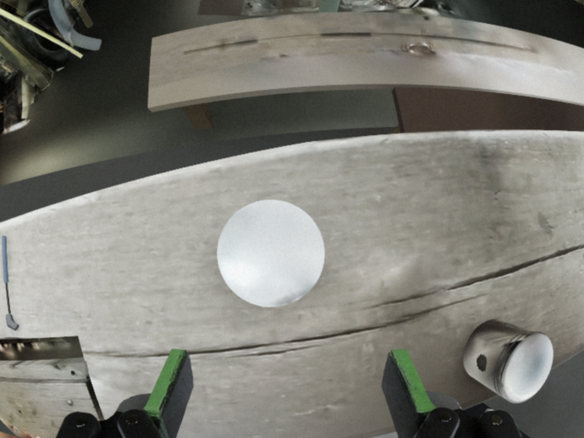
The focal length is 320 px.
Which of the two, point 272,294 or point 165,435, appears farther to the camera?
point 272,294

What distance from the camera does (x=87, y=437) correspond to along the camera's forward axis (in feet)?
0.230

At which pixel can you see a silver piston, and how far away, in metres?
(261, 258), 0.196 metres

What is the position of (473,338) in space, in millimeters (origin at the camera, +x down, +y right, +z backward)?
(117, 181, -267)

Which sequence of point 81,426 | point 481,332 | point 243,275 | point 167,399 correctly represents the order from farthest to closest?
point 481,332 > point 243,275 > point 167,399 > point 81,426

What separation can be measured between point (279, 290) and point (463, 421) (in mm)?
134

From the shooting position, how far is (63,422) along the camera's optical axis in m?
0.072

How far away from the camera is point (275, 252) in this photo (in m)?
0.196

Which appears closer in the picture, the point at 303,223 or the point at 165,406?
the point at 165,406

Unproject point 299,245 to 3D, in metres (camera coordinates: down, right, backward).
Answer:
(0.016, 0.005, -0.199)

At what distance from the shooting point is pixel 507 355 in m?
0.210

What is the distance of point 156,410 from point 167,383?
0.048 feet

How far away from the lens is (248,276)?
19.6cm

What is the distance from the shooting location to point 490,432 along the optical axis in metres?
0.073

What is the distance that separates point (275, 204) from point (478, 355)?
9.45 inches

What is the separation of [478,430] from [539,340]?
205 millimetres

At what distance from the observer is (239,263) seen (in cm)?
19.7

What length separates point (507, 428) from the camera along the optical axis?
2.85 inches
